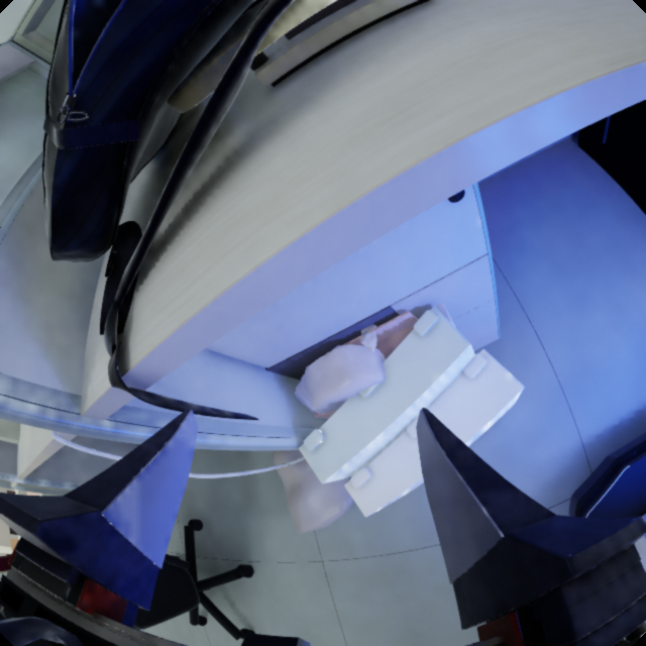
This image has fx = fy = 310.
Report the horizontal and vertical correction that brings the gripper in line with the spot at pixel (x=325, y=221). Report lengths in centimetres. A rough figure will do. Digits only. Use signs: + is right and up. (+1, +7)
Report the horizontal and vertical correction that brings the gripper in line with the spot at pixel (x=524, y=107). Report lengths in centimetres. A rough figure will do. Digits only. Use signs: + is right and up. (+8, +12)
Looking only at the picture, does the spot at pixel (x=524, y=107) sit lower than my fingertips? no
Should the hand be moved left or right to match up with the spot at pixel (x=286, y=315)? left
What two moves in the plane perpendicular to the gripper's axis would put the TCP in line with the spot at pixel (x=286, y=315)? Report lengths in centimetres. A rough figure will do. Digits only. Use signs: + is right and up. (-4, -8)
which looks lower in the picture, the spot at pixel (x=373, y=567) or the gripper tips the spot at pixel (x=373, y=567)
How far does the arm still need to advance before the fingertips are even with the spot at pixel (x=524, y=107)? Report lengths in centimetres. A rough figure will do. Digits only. 3
